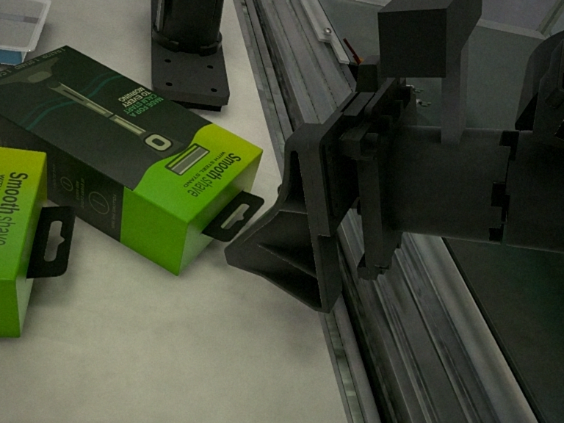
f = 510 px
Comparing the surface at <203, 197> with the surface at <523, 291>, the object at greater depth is the surface at <523, 291>.
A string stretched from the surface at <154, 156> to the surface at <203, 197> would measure 46 mm.
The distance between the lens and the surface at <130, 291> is 318 mm.
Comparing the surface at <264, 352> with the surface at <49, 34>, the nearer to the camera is the surface at <264, 352>.
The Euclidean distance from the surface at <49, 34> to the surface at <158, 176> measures 279 mm.
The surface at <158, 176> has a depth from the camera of 320 mm.
